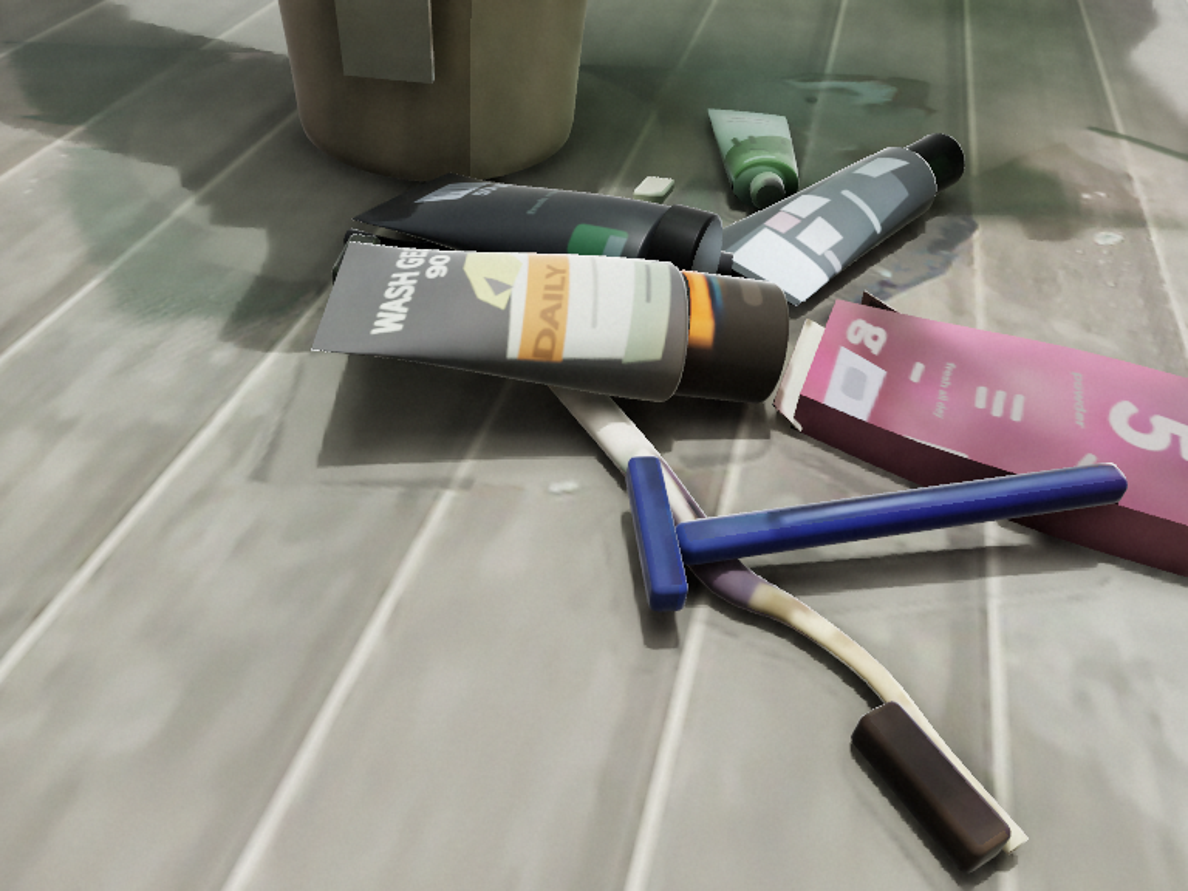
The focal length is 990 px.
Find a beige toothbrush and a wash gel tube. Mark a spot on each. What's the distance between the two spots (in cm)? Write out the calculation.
Beige toothbrush: at (927, 780), depth ≈ 18.2 cm
Wash gel tube: at (506, 302), depth ≈ 23.9 cm
Gap across the image ≈ 12.6 cm
Depth gap = 23.9 - 18.2 = 5.7 cm
Straight-line distance = √(gap across the image² + depth gap²) = √(12.6² + 5.7²) = 13.8 cm
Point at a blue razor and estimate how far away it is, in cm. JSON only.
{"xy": [859, 514], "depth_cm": 21.8}
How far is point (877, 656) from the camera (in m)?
0.214
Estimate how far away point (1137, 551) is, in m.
0.237
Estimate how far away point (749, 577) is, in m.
0.217
